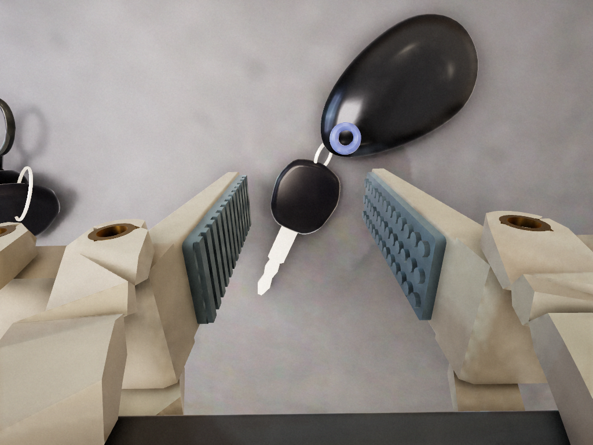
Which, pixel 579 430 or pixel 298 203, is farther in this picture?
pixel 298 203

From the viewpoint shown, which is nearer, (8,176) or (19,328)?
(19,328)

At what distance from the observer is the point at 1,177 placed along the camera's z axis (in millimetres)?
106

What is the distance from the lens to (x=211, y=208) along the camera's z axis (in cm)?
6.8

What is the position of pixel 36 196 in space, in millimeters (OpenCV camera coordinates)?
(-101, -10, 109)

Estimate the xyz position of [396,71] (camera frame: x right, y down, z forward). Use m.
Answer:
(0.035, -0.053, 0.100)

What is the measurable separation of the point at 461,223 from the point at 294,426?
0.05 meters

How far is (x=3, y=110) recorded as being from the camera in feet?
0.35

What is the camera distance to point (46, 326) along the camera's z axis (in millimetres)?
24

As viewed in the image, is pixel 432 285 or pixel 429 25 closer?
pixel 432 285

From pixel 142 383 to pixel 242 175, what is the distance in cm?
6.8

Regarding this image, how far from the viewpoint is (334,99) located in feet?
0.34

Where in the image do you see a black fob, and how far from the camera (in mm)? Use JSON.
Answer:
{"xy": [373, 105], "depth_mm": 102}

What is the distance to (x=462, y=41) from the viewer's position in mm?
100

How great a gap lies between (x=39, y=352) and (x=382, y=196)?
7.7 cm

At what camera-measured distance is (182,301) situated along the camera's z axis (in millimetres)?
51

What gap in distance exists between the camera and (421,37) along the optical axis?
98mm

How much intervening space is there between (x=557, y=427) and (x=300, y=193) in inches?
4.03
